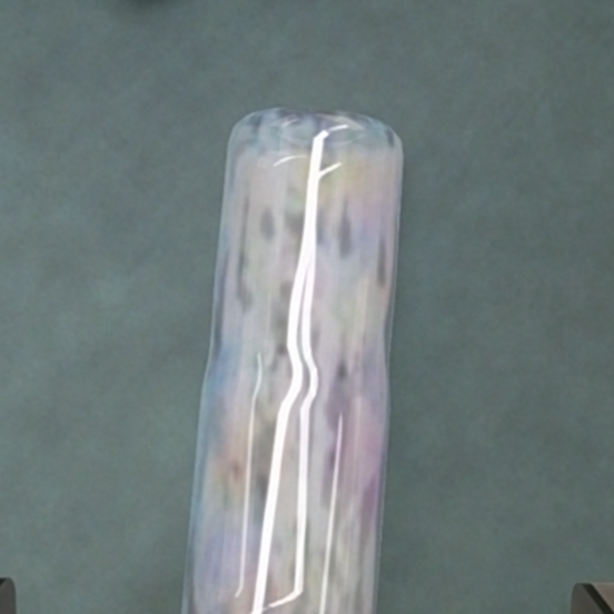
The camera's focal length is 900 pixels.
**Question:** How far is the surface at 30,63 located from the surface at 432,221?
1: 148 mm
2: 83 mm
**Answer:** 1

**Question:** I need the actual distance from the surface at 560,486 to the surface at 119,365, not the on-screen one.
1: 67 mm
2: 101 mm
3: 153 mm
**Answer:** 3

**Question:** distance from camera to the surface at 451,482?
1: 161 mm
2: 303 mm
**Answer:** 2

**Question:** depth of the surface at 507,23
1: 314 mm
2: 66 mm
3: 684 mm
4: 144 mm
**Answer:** 1

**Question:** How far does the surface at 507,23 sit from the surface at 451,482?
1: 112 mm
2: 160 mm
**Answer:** 2

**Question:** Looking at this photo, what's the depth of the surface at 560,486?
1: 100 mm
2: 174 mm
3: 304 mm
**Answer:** 3

